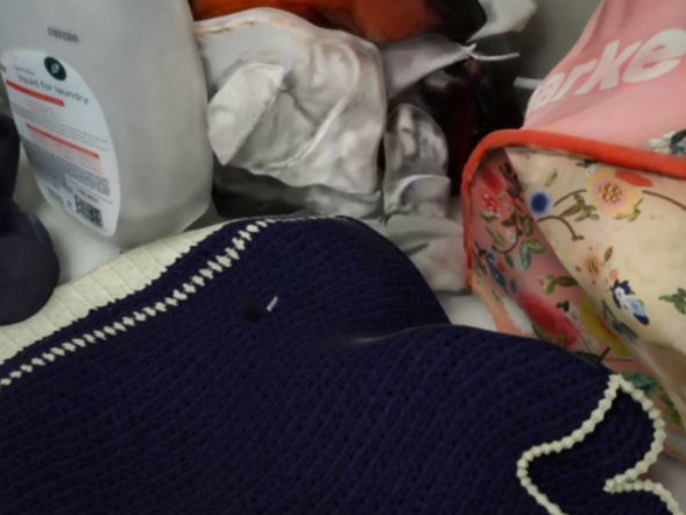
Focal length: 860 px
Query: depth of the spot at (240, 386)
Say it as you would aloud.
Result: fifty-four centimetres
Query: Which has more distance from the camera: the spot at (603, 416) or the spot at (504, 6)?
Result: the spot at (504, 6)
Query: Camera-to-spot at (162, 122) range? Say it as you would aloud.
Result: fifty-nine centimetres
